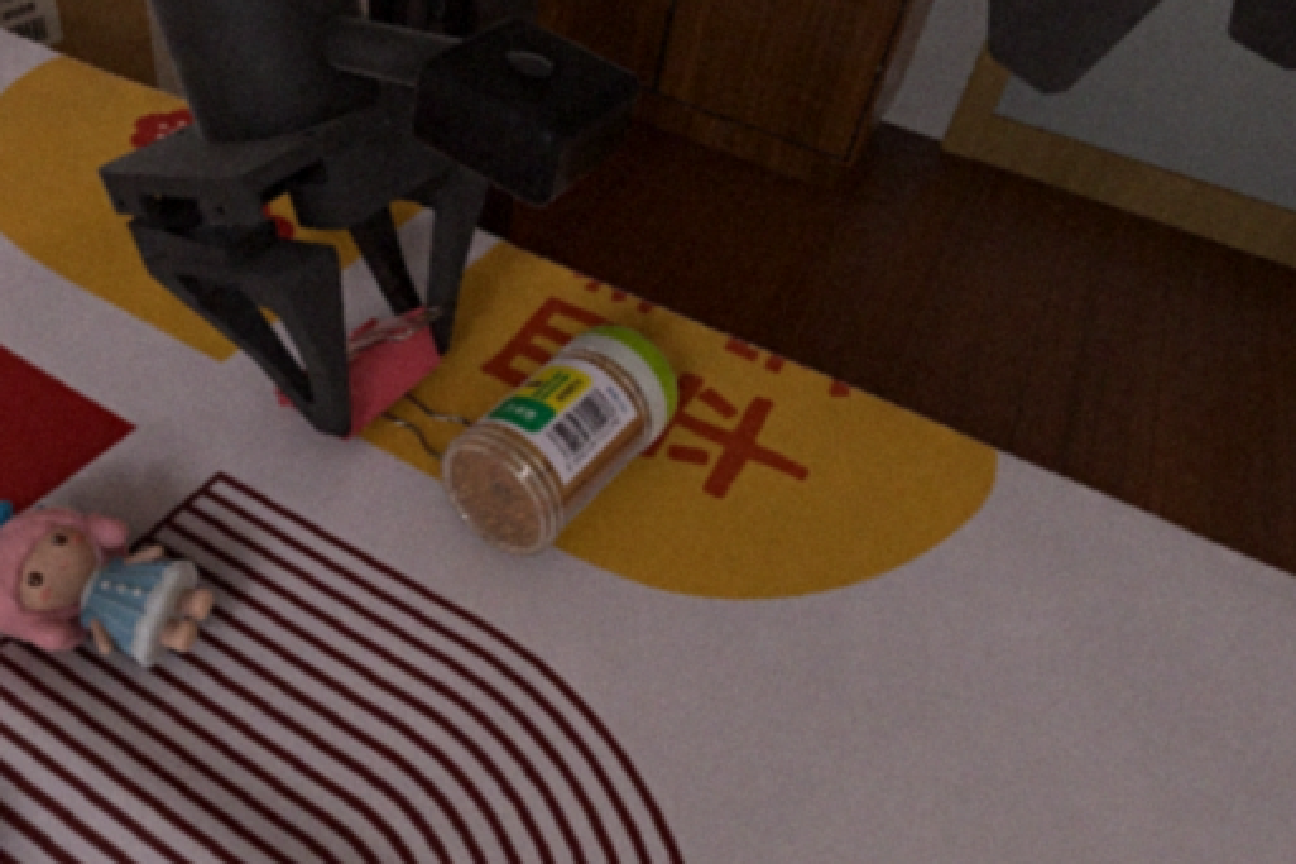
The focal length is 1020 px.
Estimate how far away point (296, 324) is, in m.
0.284
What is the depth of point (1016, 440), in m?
1.487
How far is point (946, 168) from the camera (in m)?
2.078
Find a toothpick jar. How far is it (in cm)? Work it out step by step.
Pixel: (569, 400)
Edges: (467, 526), (623, 370)
Size in pixels = √((623 - 467)² + (526 - 370)²) = 221 px
Actual size ≈ 6.8 cm
Depth = focal length · actual size / size in pixels = 1020 · 6.8 / 221 = 31.4 cm
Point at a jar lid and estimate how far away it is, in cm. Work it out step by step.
Pixel: (650, 382)
Edges: (589, 328), (670, 419)
Size in pixels = √((670 - 589)² + (419 - 328)²) = 122 px
Actual size ≈ 4.0 cm
Depth = focal length · actual size / size in pixels = 1020 · 4.0 / 122 = 33.4 cm
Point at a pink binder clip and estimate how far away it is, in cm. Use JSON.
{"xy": [405, 354], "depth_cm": 35.3}
